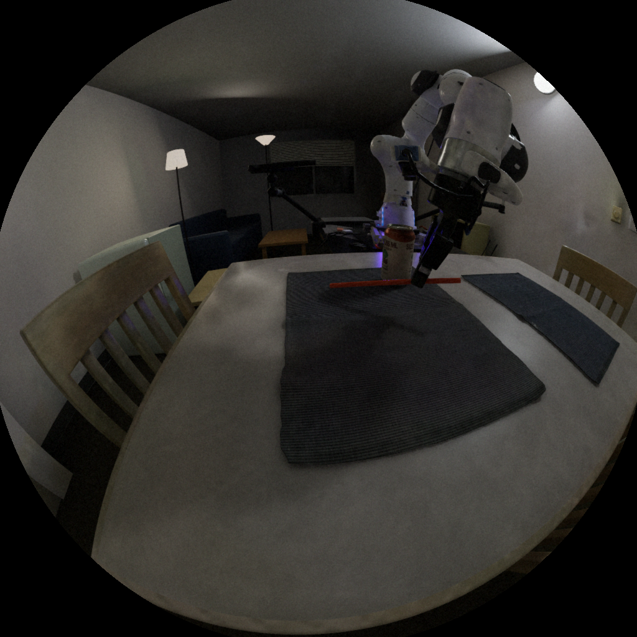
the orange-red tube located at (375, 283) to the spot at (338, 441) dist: 264 mm.
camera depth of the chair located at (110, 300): 302 mm.
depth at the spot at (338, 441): 179 mm.
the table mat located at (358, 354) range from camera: 279 mm.
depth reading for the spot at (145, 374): 1245 mm.
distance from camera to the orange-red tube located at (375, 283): 368 mm.
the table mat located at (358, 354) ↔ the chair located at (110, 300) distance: 451 mm.
